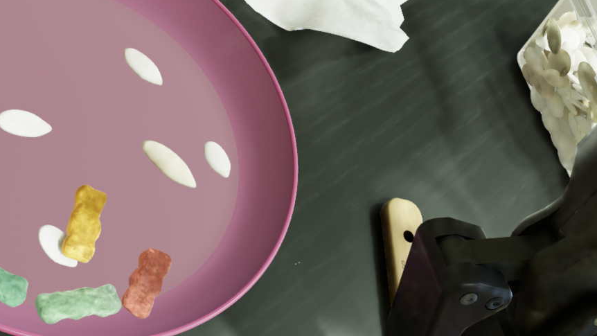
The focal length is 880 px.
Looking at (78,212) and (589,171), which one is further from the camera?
(78,212)

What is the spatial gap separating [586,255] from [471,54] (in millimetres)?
273

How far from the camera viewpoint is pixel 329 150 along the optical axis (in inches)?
16.45

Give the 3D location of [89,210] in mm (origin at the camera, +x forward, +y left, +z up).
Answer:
(327, 78, -16)

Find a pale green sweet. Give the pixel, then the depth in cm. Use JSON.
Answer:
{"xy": [48, 303], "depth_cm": 30.0}

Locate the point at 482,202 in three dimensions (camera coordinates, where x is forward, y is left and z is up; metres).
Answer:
(0.455, -0.095, -0.018)

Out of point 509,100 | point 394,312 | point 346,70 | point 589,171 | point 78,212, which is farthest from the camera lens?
point 509,100

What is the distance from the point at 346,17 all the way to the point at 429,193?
0.096 m

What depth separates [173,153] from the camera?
36.4 cm

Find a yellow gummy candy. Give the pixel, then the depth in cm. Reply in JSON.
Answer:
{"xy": [90, 210], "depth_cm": 32.7}

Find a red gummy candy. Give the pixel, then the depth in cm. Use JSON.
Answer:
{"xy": [143, 280], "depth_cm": 32.3}

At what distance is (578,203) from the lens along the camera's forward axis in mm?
253

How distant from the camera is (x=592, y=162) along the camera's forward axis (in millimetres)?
253

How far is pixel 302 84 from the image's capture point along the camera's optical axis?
0.429 m

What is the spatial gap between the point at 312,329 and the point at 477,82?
0.201 metres

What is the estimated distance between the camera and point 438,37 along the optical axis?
1.642ft

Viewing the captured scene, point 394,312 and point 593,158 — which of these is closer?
point 593,158

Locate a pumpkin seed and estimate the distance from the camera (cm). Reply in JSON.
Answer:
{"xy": [46, 234], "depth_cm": 31.9}

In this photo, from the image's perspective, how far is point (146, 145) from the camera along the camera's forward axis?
36.0cm

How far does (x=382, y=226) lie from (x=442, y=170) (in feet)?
0.197

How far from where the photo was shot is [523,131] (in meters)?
0.500
